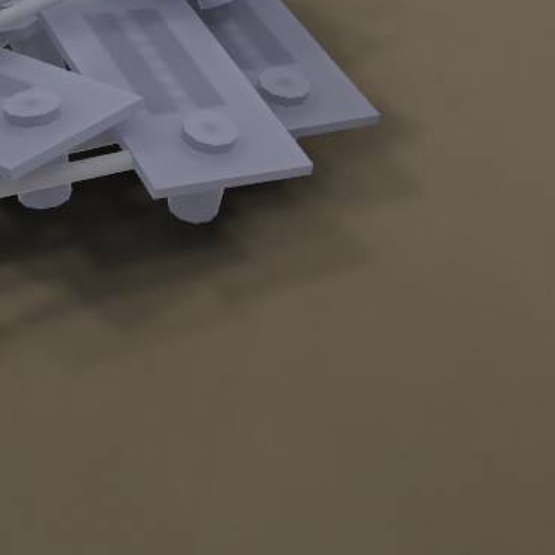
The distance separating the surface at column 263, row 80 and the surface at column 277, row 445 is roughly 0.05m.
Seen from the camera, the piled tag seal near column 3, row 112 lies at a depth of 0.15m.
Depth-wise, the surface at column 393, row 12 exceeds the surface at column 263, row 80 by 0.05m.
Looking through the camera, the surface at column 34, row 257 is about 0.16m away.
From where the picture was taken, the surface at column 449, row 213 is about 0.18m away.
The distance separating the piled tag seal near column 3, row 112 and the surface at column 224, row 409 is roughly 0.04m.
The distance separating the surface at column 62, row 452 and the surface at column 393, row 12 is roughly 0.11m.
In the real scene, the surface at column 34, row 257 and the surface at column 449, row 213 are separated by 0.05m, point to point.
